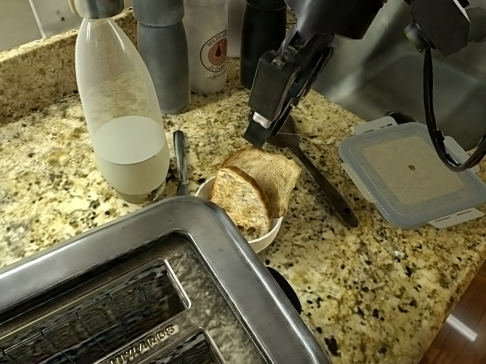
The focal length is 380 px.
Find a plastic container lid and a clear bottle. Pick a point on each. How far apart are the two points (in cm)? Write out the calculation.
Plastic container lid: pixel (400, 146), depth ≈ 60.1 cm
Clear bottle: pixel (117, 95), depth ≈ 37.0 cm
Gap in the image plane ≈ 36.9 cm
Depth gap = 60.1 - 37.0 = 23.1 cm
Distance = sqrt(gap in the image plane^2 + depth gap^2) = sqrt(36.9^2 + 23.1^2) = 43.5 cm
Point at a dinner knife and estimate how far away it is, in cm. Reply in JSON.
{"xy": [181, 148], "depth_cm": 57.4}
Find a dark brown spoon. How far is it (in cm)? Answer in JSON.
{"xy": [291, 136], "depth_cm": 57.8}
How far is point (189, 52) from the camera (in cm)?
61.6
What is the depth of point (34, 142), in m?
0.58
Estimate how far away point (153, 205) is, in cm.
27.7
